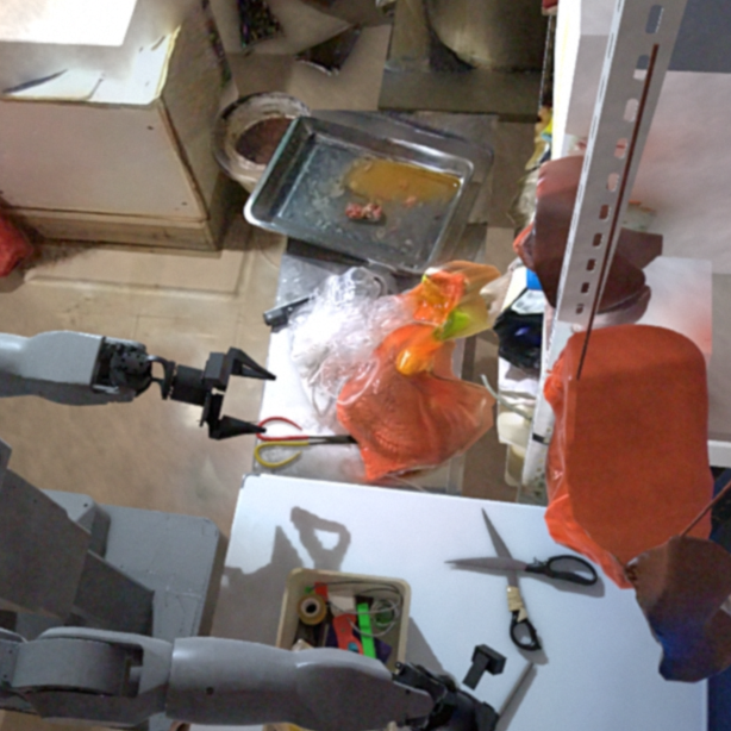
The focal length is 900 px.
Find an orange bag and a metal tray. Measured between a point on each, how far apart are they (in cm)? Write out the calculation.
Orange bag: pixel (401, 417), depth ≈ 152.1 cm
Metal tray: pixel (295, 175), depth ≈ 188.3 cm
Difference across the image ≈ 53.5 cm
Depth difference = 188.3 - 152.1 = 36.2 cm
Distance = √(difference across the image² + depth difference²) = √(53.5² + 36.2²) = 64.6 cm
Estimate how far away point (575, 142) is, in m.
1.09
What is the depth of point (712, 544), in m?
0.90
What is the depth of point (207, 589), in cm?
210.4
